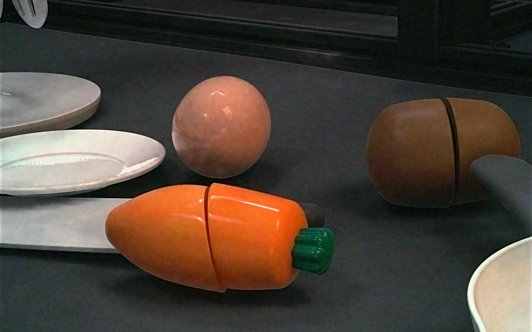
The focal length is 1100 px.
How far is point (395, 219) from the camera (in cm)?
43.9
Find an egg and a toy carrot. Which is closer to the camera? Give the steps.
Egg: pixel (225, 138), depth ≈ 46.9 cm
Toy carrot: pixel (242, 233), depth ≈ 35.6 cm
Depths: 35.6 < 46.9
Answer: toy carrot
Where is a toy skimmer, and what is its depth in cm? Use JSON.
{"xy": [35, 19], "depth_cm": 61.4}
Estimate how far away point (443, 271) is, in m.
0.39
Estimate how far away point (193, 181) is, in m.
0.49
